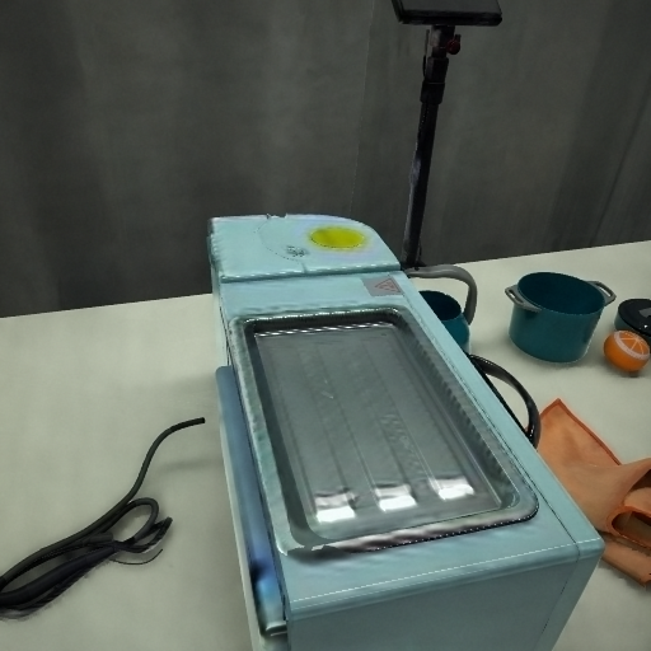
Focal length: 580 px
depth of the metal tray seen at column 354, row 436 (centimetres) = 37.9
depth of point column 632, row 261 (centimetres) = 105.7
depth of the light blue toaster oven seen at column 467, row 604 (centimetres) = 30.6
